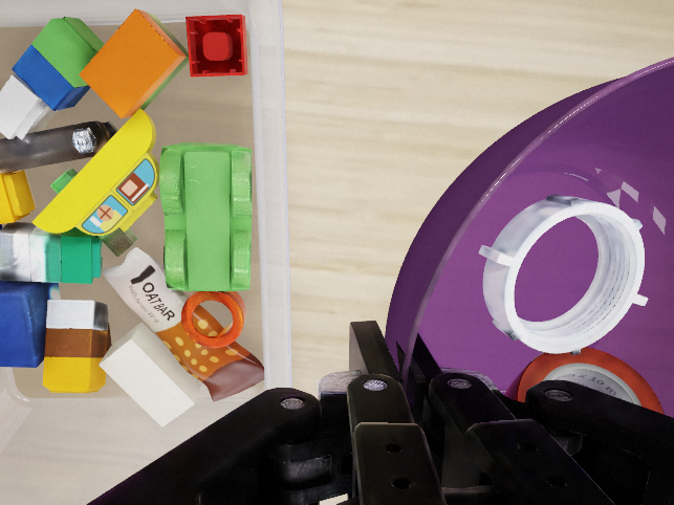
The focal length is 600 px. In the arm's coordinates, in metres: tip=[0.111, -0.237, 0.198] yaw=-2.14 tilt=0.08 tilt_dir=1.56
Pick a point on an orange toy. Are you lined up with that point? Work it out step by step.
Orange toy: pixel (143, 67)
Spot straight below the gripper: (340, 185)
Error right in the image ≈ -0.111 m
Error up in the image ≈ 0.076 m
Image right, in the arm's axes = (cos(yaw), sin(yaw)) = (cos(-2.14), sin(-2.14)) = (-0.539, -0.842)
Image up, in the arm's axes = (-sin(yaw), cos(yaw)) = (0.842, -0.539)
Move = error right × image right + error up × image up = -0.111 × (-0.539, -0.842) + 0.076 × (0.842, -0.539) = (0.124, 0.052) m
New position = tip + move = (0.111, -0.237) + (0.124, 0.052) = (0.235, -0.185) m
Length of the move = √(0.124² + 0.052²) = 0.134 m
Lined up (within 0.02 m)? 0.134 ≥ 0.02, so no
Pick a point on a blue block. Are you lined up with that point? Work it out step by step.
Blue block: pixel (2, 339)
Spot straight below the gripper: (340, 185)
Error right in the image ≈ -0.219 m
Error up in the image ≈ -0.085 m
Image right, in the arm's axes = (cos(yaw), sin(yaw)) = (cos(-2.14), sin(-2.14)) = (-0.539, -0.842)
Image up, in the arm's axes = (-sin(yaw), cos(yaw)) = (0.842, -0.539)
Move = error right × image right + error up × image up = -0.219 × (-0.539, -0.842) + (-0.085) × (0.842, -0.539) = (0.046, 0.230) m
New position = tip + move = (0.111, -0.237) + (0.046, 0.230) = (0.157, -0.007) m
Length of the move = √(0.046² + 0.230²) = 0.235 m
Lined up (within 0.02 m)? 0.235 ≥ 0.02, so no
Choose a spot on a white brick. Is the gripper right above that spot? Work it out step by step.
White brick: pixel (25, 118)
Spot straight below the gripper: (340, 185)
Error right in the image ≈ -0.188 m
Error up in the image ≈ 0.049 m
Image right, in the arm's axes = (cos(yaw), sin(yaw)) = (cos(-2.14), sin(-2.14)) = (-0.539, -0.842)
Image up, in the arm's axes = (-sin(yaw), cos(yaw)) = (0.842, -0.539)
Move = error right × image right + error up × image up = -0.188 × (-0.539, -0.842) + 0.049 × (0.842, -0.539) = (0.143, 0.132) m
New position = tip + move = (0.111, -0.237) + (0.143, 0.132) = (0.254, -0.105) m
Length of the move = √(0.143² + 0.132²) = 0.195 m
Lined up (within 0.02 m)? 0.195 ≥ 0.02, so no
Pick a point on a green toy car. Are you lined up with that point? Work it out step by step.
Green toy car: pixel (194, 195)
Spot straight below the gripper: (340, 185)
Error right in the image ≈ -0.092 m
Error up in the image ≈ 0.001 m
Image right, in the arm's axes = (cos(yaw), sin(yaw)) = (cos(-2.14), sin(-2.14)) = (-0.539, -0.842)
Image up, in the arm's axes = (-sin(yaw), cos(yaw)) = (0.842, -0.539)
Move = error right × image right + error up × image up = -0.092 × (-0.539, -0.842) + 0.001 × (0.842, -0.539) = (0.050, 0.077) m
New position = tip + move = (0.111, -0.237) + (0.050, 0.077) = (0.161, -0.160) m
Length of the move = √(0.050² + 0.077²) = 0.092 m
Lined up (within 0.02 m)? 0.092 ≥ 0.02, so no
